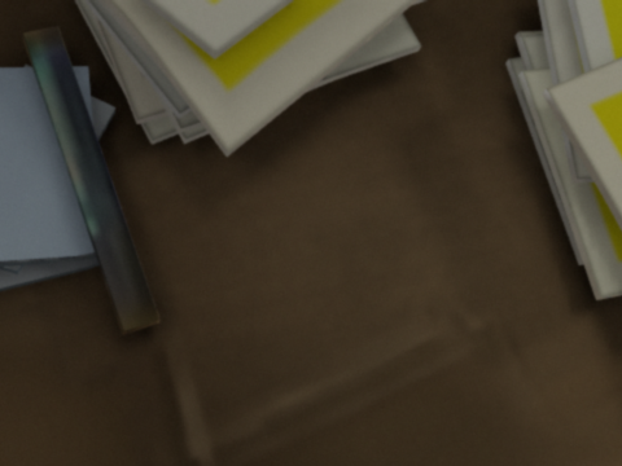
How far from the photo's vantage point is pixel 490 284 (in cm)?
40.1

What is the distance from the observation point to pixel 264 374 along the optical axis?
0.367 metres

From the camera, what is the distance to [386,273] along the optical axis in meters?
0.391

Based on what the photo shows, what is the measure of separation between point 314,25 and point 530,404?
0.566ft

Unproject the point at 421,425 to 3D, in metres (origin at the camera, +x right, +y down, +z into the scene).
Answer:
(0.043, 0.074, 0.376)

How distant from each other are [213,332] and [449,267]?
0.332ft

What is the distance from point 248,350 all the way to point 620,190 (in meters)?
0.154

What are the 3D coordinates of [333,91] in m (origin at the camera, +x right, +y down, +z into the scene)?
(0.010, -0.060, 0.412)

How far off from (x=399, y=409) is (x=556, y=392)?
0.222 ft

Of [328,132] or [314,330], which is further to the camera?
[328,132]

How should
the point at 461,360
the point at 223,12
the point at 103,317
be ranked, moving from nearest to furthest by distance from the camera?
1. the point at 223,12
2. the point at 103,317
3. the point at 461,360

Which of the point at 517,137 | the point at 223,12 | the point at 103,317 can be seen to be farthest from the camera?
the point at 517,137

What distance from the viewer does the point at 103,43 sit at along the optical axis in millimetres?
390

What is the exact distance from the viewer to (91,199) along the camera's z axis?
1.147 feet

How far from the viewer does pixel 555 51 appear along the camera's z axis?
408mm

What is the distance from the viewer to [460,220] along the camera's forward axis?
0.406 metres

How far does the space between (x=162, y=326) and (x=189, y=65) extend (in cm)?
9.8

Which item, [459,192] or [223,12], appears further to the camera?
[459,192]

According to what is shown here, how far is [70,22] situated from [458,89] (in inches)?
6.54

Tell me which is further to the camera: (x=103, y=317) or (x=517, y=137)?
(x=517, y=137)

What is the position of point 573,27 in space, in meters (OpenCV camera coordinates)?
(0.112, -0.087, 0.414)

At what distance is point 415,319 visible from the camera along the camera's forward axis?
38.8 cm

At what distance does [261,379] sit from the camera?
1.201 feet
